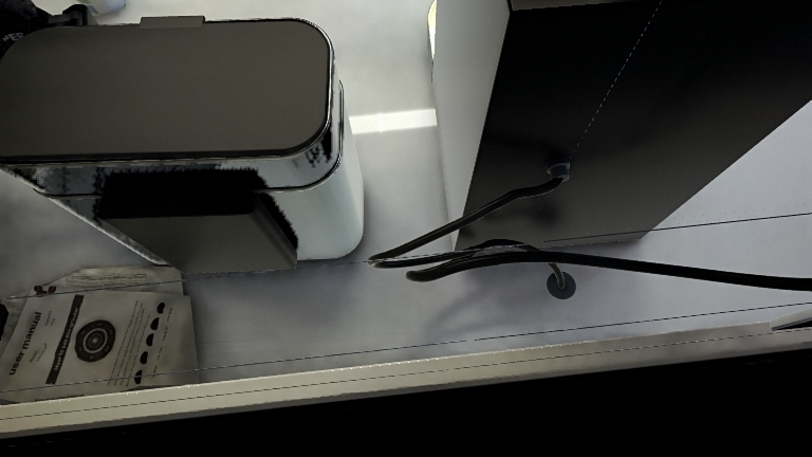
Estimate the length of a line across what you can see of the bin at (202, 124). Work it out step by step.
Physical span ≈ 22.6 cm
Edge pixels: (181, 16), (181, 272)
Span in pixels = 272 - 16 = 256 px
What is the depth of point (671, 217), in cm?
52.4
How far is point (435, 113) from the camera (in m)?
0.58
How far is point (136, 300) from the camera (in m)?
0.49
